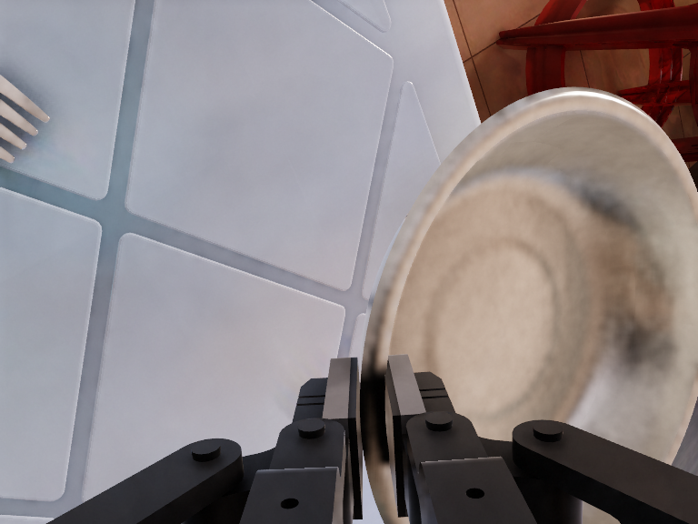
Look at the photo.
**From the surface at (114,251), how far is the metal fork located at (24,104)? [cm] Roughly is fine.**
6

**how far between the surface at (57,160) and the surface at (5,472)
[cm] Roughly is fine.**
11

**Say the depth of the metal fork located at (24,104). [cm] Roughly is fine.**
19

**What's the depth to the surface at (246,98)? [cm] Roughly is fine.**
24

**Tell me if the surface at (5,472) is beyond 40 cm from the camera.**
Nope

